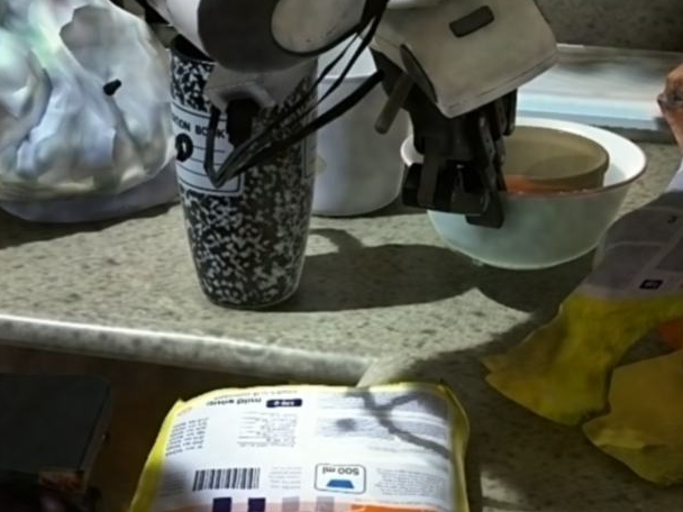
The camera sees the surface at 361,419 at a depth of 101.6 cm.
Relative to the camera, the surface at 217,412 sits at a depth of 102.7 cm.
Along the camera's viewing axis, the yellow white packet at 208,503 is 95.2 cm out.
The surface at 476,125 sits 107.9 cm from the camera.
